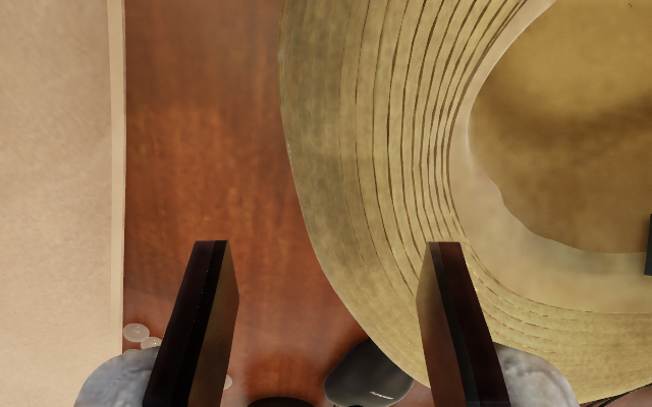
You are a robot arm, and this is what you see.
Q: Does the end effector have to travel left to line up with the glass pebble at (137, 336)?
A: Yes.
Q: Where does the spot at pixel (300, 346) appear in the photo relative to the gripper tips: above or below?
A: In the photo, the spot at pixel (300, 346) is below the gripper tips.
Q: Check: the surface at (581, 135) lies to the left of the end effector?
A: No.
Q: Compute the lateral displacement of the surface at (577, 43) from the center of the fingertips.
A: Measured left/right from the fingertips, the surface at (577, 43) sits 13cm right.
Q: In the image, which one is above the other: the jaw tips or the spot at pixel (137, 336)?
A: In the image, the jaw tips are above the spot at pixel (137, 336).
